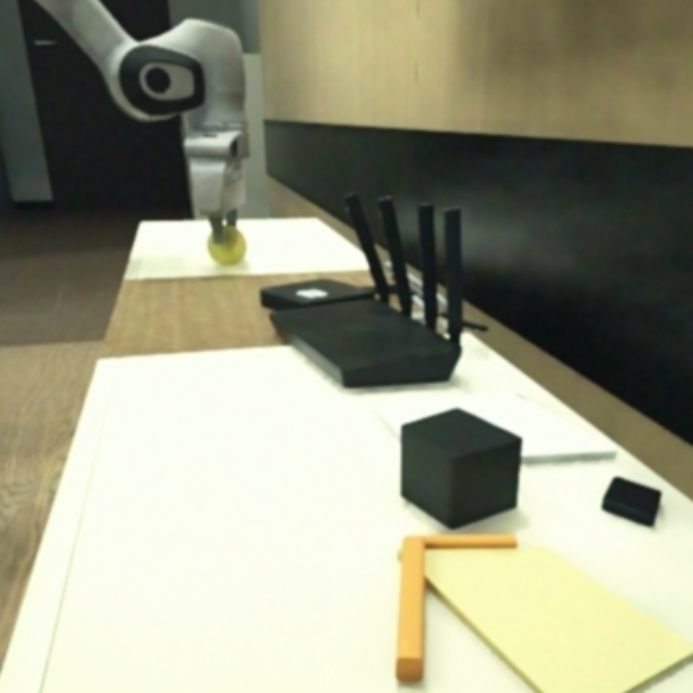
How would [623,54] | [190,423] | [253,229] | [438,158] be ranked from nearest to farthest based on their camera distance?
[190,423] → [623,54] → [438,158] → [253,229]

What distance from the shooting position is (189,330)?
2.590 ft

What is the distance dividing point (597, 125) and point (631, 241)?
136 millimetres

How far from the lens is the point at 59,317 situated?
2397mm

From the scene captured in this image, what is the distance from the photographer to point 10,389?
1.757m

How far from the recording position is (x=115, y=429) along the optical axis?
536 mm

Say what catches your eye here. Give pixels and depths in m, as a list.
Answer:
- small black block [633, 497]: 0.406 m
- black cube [438, 451]: 0.386 m
- black router [345, 355]: 0.627 m

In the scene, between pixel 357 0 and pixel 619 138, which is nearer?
pixel 619 138

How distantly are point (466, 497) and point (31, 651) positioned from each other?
23.3 cm

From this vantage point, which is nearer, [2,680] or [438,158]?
[2,680]

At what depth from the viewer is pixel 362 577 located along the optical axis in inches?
13.81

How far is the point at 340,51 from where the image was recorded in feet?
5.727

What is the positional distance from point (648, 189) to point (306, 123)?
1748mm

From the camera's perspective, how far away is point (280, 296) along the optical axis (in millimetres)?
848

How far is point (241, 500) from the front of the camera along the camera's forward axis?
43.0 centimetres

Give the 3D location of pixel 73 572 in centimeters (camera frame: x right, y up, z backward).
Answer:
(-14.4, -12.1, -36.2)

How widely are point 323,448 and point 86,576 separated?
19.0 centimetres

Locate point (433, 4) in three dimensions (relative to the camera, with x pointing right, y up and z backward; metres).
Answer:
(0.139, 0.528, -1.120)
